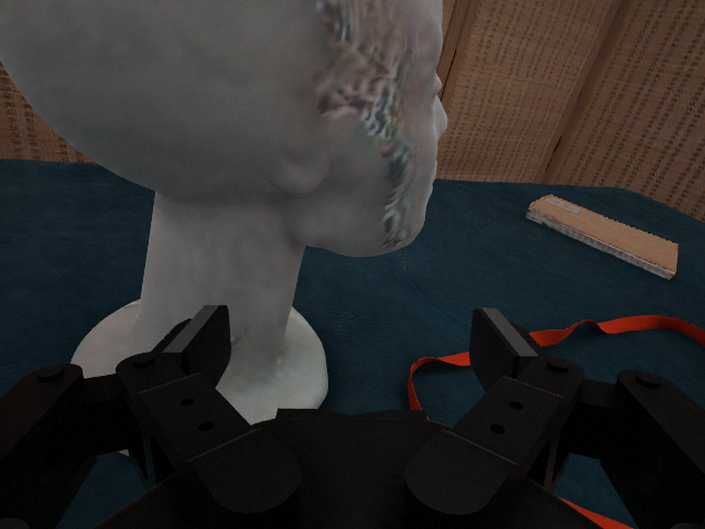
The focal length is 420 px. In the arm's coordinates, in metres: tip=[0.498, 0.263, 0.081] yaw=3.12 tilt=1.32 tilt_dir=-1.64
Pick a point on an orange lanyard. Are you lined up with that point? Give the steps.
Orange lanyard: at (649, 323)
Going straight down, the gripper lands at: (303, 501)
Offset right in the picture: about 0.340 m
Offset up in the picture: about 0.225 m
Picture right, in the arm's axes = (cos(yaw), sin(yaw)) = (cos(3.12), sin(3.12)) = (-1.000, 0.022)
Picture up, in the arm's axes = (-sin(yaw), cos(yaw)) = (-0.022, -1.000)
Move = offset right * picture right + offset up * picture up = 0.340 * (-1.000, 0.022) + 0.225 * (-0.022, -1.000) = (-0.345, -0.218) m
Target = tip + move = (0.498, 0.263) + (-0.345, -0.218) = (0.153, 0.045) m
Distance to move = sqrt((-0.345)^2 + (-0.218)^2) = 0.408 m
Lined up (within 0.02 m)? 0.408 >= 0.02, so no
